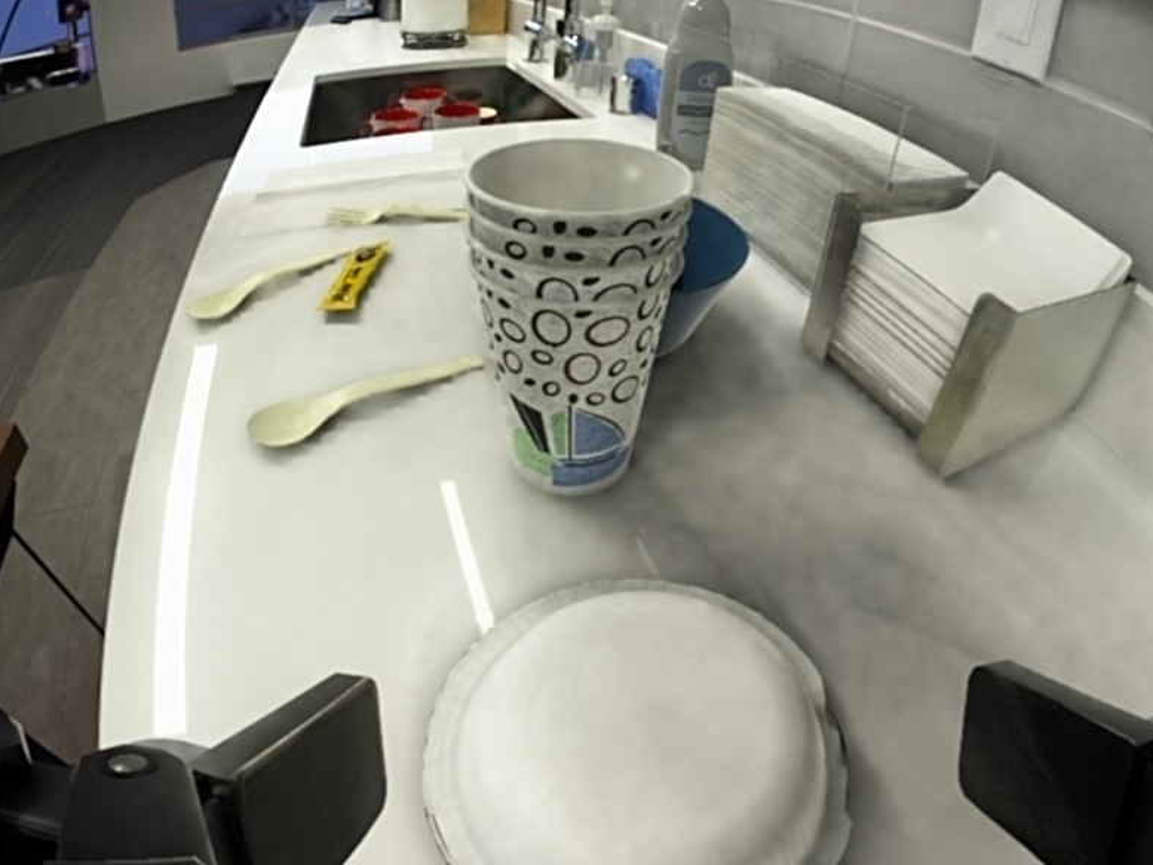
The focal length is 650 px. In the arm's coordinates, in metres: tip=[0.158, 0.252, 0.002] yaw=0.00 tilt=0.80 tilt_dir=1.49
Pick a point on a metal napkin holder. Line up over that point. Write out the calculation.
Metal napkin holder: at (1003, 376)
Where the gripper would land: (633, 833)
Gap right in the image ≈ 0.187 m
Gap up in the image ≈ 0.192 m
Image right, in the arm's axes = (cos(yaw), sin(yaw)) = (cos(0.00), sin(0.00)) = (1.000, 0.000)
Image up, in the arm's axes = (-sin(yaw), cos(yaw)) = (0.000, 1.000)
Move = gap right * image right + gap up * image up = 0.187 * (1.000, 0.000) + 0.192 * (0.000, 1.000) = (0.187, 0.192) m
Target = tip + move = (0.158, 0.252) + (0.187, 0.192) = (0.345, 0.444) m
Length of the move = sqrt(0.187^2 + 0.192^2) = 0.268 m
Lined up already (within 0.02 m)? 0.268 >= 0.02, so no
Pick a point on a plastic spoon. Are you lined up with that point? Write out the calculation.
Plastic spoon: at (288, 429)
Where the gripper would land: (633, 833)
Gap right in the image ≈ -0.186 m
Gap up in the image ≈ 0.196 m
Image right, in the arm's axes = (cos(yaw), sin(yaw)) = (cos(0.00), sin(0.00)) = (1.000, 0.000)
Image up, in the arm's axes = (-sin(yaw), cos(yaw)) = (0.000, 1.000)
Move = gap right * image right + gap up * image up = -0.186 * (1.000, 0.000) + 0.196 * (0.000, 1.000) = (-0.186, 0.196) m
Target = tip + move = (0.158, 0.252) + (-0.186, 0.196) = (-0.028, 0.448) m
Length of the move = sqrt((-0.186)^2 + 0.196^2) = 0.270 m
Lined up (within 0.02 m)? 0.270 >= 0.02, so no
